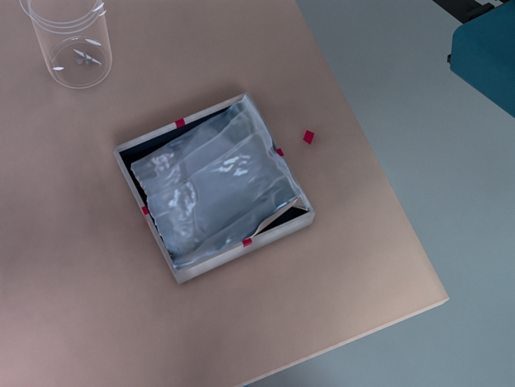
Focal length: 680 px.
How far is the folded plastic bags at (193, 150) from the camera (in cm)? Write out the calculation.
True size ≈ 16.6 cm
Endpoints: (139, 184), (258, 112)
Size in pixels = √((258 − 139)² + (184 − 112)²) = 139 px
Depth = focal length × true size / size in pixels = 680 × 16.6 / 139 = 81.2 cm
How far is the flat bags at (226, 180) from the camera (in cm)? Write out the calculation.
True size ≈ 16.3 cm
Endpoints: (156, 226), (274, 150)
Size in pixels = √((274 − 156)² + (226 − 150)²) = 140 px
Depth = focal length × true size / size in pixels = 680 × 16.3 / 140 = 79.2 cm
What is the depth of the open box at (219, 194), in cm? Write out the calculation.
True size ≈ 17.9 cm
Endpoints: (184, 117), (246, 253)
Size in pixels = √((246 − 184)² + (253 − 117)²) = 149 px
Depth = focal length × true size / size in pixels = 680 × 17.9 / 149 = 81.7 cm
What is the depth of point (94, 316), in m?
0.757
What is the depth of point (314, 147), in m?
0.866
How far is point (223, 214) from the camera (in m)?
0.784
